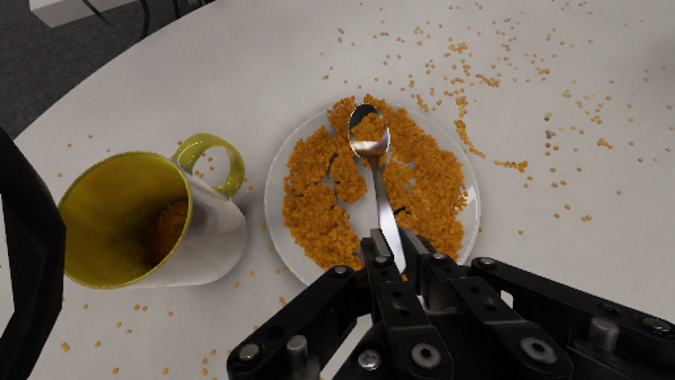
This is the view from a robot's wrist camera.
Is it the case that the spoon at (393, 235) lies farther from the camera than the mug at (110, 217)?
No.
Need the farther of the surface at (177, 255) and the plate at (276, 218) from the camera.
plate at (276, 218)
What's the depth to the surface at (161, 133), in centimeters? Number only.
28.7
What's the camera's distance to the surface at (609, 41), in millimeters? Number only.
307
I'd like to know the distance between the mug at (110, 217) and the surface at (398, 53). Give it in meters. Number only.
0.315
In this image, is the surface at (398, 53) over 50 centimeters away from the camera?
No.
